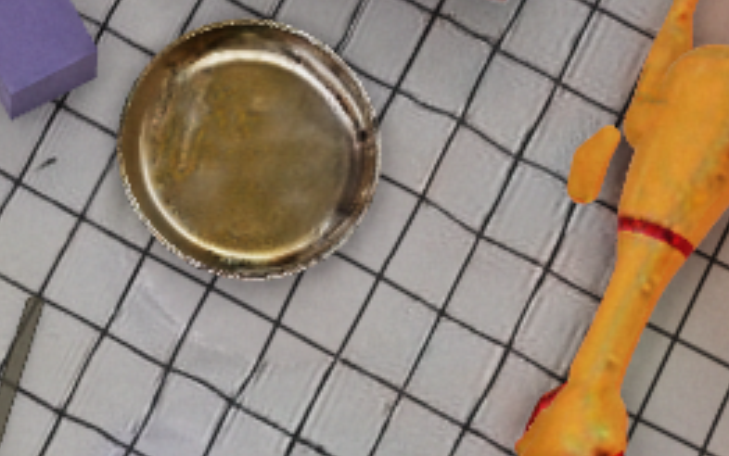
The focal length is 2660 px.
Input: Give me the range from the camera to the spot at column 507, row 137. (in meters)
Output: 1.43 m
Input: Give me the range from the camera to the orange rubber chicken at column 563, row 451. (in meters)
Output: 1.36 m
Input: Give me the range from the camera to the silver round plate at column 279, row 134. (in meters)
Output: 1.42 m
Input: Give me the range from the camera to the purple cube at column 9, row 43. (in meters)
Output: 1.36 m
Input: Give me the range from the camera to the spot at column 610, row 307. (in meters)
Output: 1.38 m
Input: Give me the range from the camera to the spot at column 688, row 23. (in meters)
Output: 1.44 m
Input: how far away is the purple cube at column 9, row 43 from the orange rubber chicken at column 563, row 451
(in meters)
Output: 0.35 m
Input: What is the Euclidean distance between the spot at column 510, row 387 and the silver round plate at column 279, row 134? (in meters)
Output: 0.18 m
